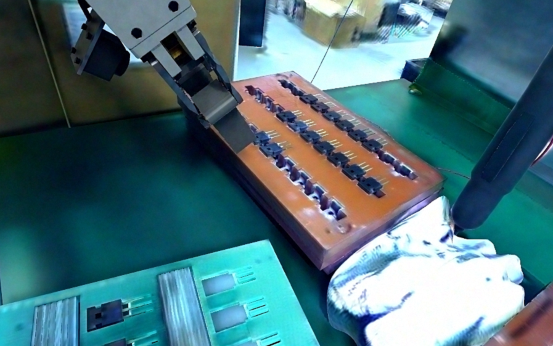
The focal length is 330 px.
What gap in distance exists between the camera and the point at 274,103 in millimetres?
435

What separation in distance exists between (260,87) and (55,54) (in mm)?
256

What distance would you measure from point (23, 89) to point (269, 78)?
31.5cm

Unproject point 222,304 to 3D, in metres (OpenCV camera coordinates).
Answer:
(-0.039, 0.095, 0.240)

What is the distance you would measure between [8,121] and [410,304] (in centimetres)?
52.2

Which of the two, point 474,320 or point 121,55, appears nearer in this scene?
point 121,55

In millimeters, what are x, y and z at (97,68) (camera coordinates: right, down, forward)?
(-105, -62, 204)

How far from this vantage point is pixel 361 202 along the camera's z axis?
31.2 centimetres

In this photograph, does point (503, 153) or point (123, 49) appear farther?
point (503, 153)

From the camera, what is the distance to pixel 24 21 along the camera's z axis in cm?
40.0

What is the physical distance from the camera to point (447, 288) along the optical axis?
0.845 ft

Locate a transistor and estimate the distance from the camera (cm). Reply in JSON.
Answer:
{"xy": [272, 152], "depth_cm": 35.1}

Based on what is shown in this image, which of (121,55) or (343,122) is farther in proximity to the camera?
(343,122)

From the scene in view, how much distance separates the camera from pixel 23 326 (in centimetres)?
21.4

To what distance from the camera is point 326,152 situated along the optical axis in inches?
14.47

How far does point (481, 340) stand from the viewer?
24.9cm

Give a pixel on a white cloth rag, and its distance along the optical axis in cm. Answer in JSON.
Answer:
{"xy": [391, 321], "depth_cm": 23.6}

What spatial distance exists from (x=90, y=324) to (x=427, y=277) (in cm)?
25.5

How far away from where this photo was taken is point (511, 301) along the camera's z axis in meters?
0.255
